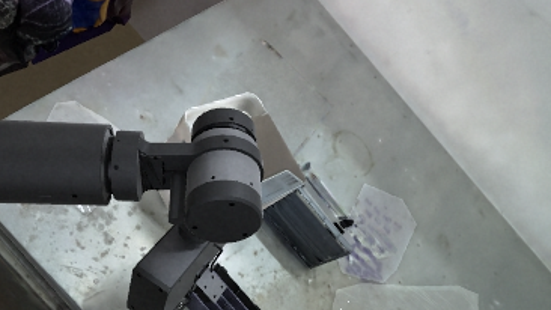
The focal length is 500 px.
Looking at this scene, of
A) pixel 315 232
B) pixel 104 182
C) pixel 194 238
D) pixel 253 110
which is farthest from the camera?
pixel 315 232

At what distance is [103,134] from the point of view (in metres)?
0.376

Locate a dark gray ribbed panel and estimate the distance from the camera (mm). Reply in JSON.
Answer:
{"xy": [292, 218], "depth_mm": 884}

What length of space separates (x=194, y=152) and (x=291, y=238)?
0.557m

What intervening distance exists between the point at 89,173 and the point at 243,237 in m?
0.126

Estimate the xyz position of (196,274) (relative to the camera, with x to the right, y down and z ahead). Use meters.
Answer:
(-0.089, 0.135, 0.554)

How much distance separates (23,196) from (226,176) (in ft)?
0.513

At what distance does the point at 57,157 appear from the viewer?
1.186 ft

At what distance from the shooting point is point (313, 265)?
0.916 metres

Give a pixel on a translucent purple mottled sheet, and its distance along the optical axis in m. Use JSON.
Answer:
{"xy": [374, 249], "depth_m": 1.030}

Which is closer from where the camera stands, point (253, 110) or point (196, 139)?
point (196, 139)

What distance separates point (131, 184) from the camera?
14.85 inches

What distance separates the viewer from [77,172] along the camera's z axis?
0.364m

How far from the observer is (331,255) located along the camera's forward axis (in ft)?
2.887

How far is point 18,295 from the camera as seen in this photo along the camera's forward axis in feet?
2.725

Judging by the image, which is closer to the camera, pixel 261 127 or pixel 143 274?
pixel 143 274

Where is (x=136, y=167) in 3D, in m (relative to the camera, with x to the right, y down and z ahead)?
(-0.106, 0.010, 0.374)

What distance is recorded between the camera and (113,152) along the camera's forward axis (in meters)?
0.373
